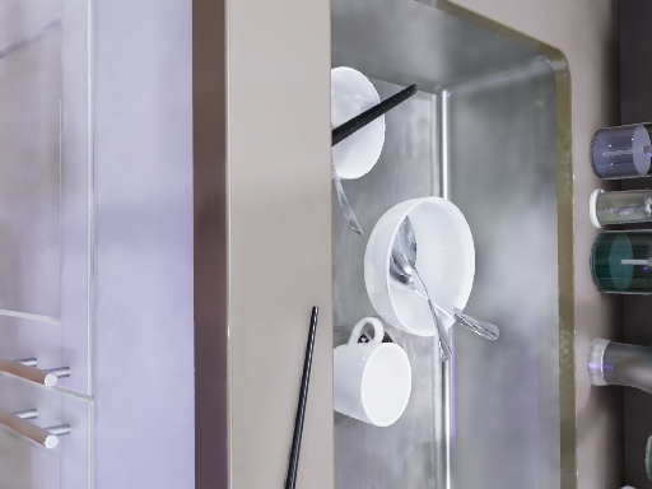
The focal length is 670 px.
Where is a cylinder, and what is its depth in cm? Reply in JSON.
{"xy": [594, 364], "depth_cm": 78.1}
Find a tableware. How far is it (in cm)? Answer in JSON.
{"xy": [403, 255], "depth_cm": 77.1}
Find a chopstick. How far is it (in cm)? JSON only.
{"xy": [385, 102], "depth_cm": 69.0}
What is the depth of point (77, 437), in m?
0.598
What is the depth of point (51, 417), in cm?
63.7
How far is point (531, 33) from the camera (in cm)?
70.6
